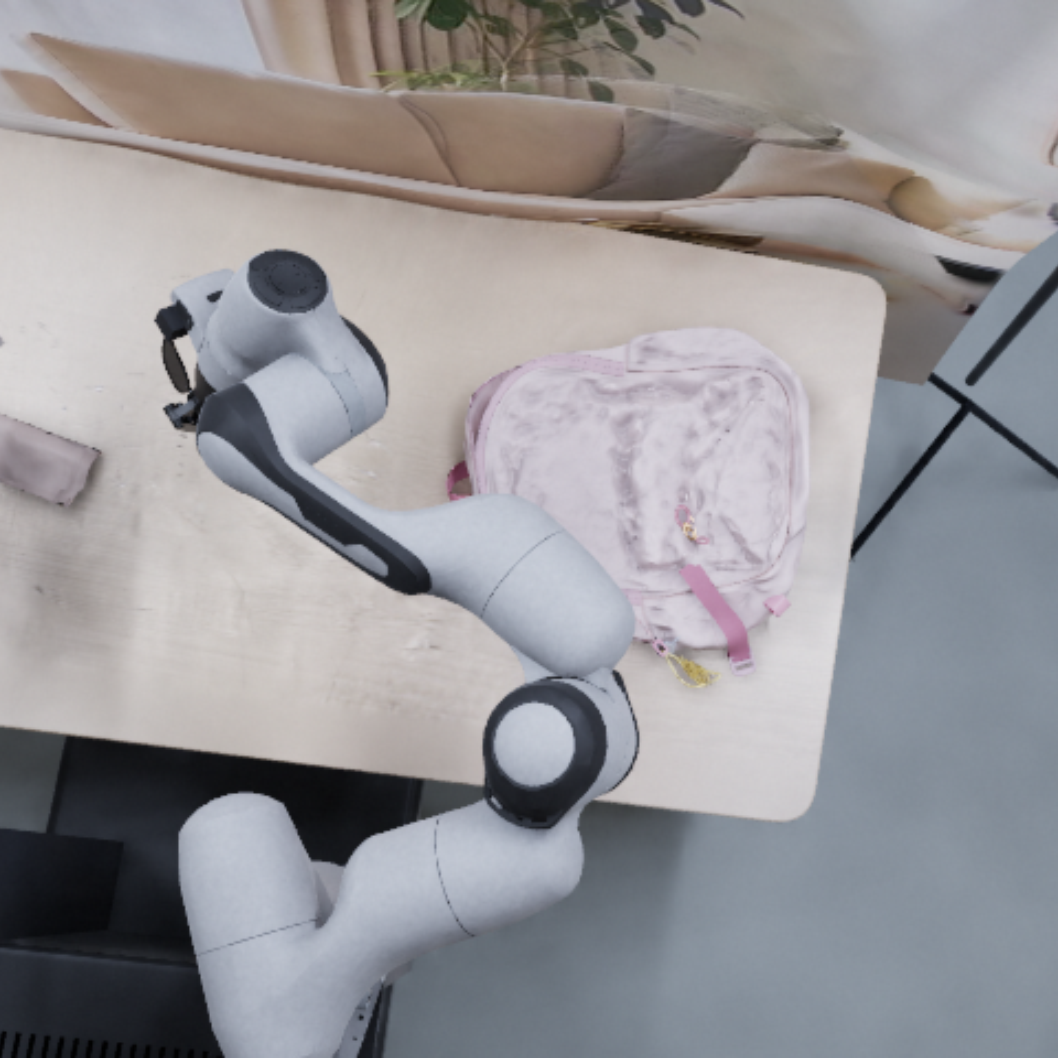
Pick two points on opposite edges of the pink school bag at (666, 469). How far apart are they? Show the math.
Physical span ~ 39.9 cm
Edges: (528, 361), (797, 572)
Span in the image = sqrt((797 - 528)**2 + (572 - 361)**2) = 342 px
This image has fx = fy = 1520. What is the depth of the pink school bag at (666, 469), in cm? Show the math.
Depth = focal length * physical span / span in the image = 1520 * 39.9 / 342 = 177.3 cm
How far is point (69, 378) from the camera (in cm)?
180.4
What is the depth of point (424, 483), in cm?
182.1
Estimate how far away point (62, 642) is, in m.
1.733
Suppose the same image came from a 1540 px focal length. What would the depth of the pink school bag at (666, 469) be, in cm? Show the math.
Depth = focal length * physical span / span in the image = 1540 * 39.9 / 342 = 179.7 cm
